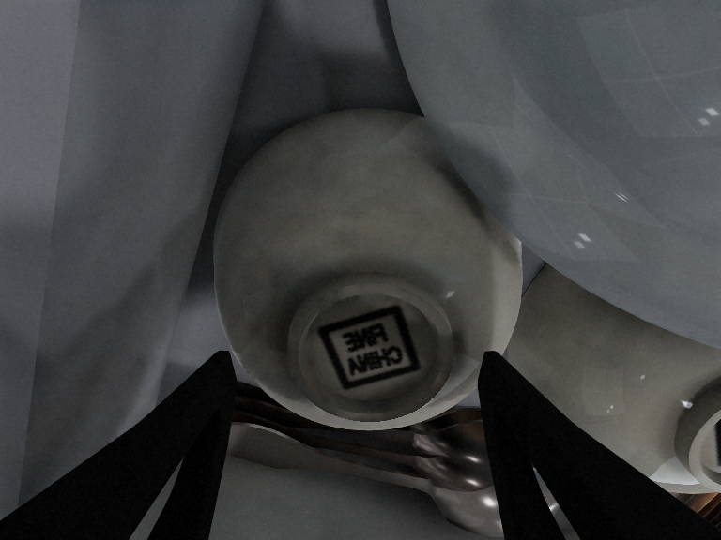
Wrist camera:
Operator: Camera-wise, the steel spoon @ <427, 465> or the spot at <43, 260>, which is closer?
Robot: the spot at <43, 260>
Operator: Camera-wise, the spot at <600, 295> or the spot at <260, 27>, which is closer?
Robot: the spot at <600, 295>
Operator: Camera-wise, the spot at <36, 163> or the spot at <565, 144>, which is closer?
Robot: the spot at <36, 163>
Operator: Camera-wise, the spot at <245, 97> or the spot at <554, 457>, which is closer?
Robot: the spot at <554, 457>
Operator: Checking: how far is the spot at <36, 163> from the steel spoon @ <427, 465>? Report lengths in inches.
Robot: 7.4 inches
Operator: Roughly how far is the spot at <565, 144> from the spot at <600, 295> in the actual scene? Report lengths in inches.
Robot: 1.5 inches
